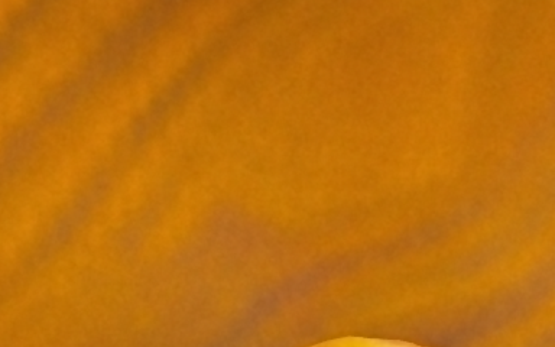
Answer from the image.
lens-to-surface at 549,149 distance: 17 centimetres
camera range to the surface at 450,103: 17 centimetres
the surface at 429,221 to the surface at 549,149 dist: 2 centimetres
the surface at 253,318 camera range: 18 centimetres
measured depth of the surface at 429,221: 17 centimetres
